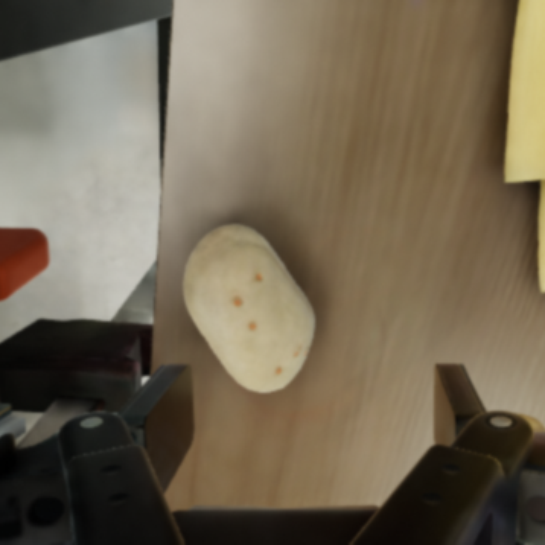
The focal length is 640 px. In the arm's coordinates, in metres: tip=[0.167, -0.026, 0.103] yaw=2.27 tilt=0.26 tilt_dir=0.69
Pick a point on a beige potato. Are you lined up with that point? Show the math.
Beige potato: at (226, 268)
Where the gripper would land: (326, 274)
Gap right in the picture ~ -0.030 m
Gap up in the picture ~ 0.015 m
Picture right, in the arm's axes = (cos(yaw), sin(yaw)) = (cos(2.27), sin(2.27)) = (-0.644, 0.765)
Picture up, in the arm's axes = (-sin(yaw), cos(yaw)) = (-0.765, -0.644)
Move = gap right * picture right + gap up * picture up = -0.030 * (-0.644, 0.765) + 0.015 * (-0.765, -0.644) = (0.008, -0.033) m
New position = tip + move = (0.167, -0.026) + (0.008, -0.033) = (0.175, -0.059) m
Length of the move = sqrt(0.008**2 + (-0.033)**2) = 0.034 m
Lined up (within 0.02 m)? 0.034 >= 0.02, so no
